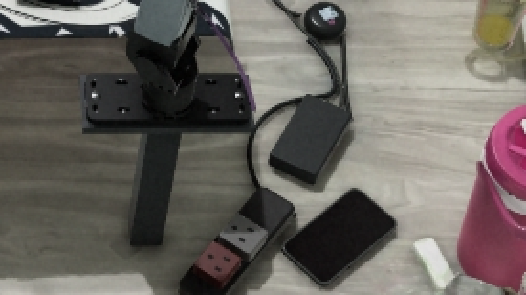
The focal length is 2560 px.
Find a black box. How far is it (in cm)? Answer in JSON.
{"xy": [314, 127], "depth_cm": 345.8}
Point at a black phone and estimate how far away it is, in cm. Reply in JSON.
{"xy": [368, 225], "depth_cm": 338.8}
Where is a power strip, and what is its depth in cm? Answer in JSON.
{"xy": [215, 282], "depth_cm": 329.0}
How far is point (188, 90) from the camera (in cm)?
307.9
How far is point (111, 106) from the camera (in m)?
3.11
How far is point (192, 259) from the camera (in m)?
3.35
